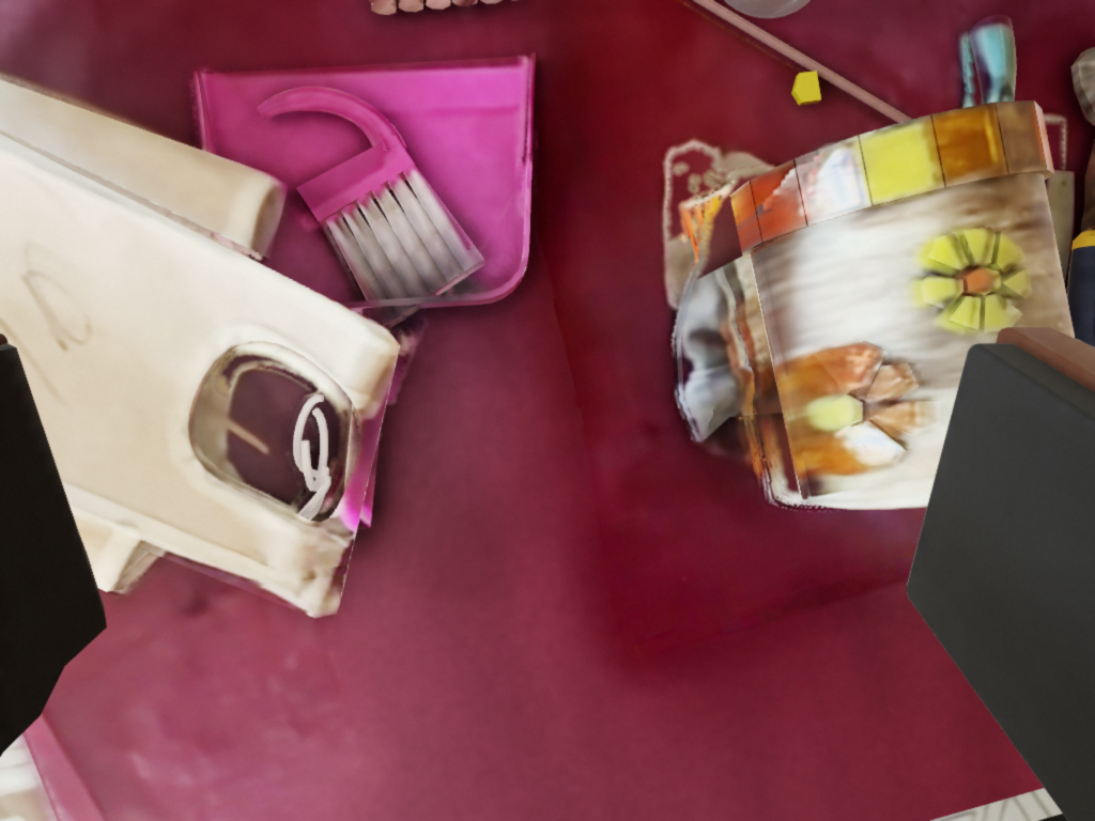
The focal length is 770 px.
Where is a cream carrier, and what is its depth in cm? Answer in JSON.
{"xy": [116, 374], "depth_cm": 29.4}
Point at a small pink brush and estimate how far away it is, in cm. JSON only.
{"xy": [441, 251], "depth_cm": 32.8}
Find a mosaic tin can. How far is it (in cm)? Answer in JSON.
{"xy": [915, 201], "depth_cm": 25.1}
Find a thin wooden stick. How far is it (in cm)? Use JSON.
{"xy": [706, 3], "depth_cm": 34.6}
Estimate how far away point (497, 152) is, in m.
0.344
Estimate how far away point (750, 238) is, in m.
0.297
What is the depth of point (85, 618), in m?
0.065
